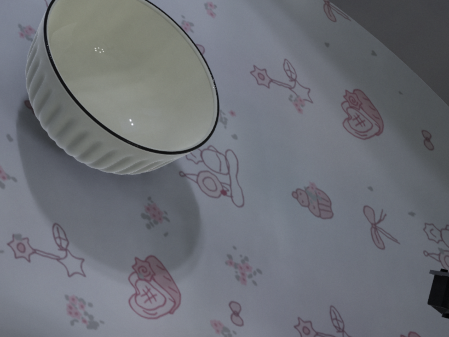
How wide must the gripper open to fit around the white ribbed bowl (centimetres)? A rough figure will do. 12
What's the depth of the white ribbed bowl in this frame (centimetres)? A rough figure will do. 126
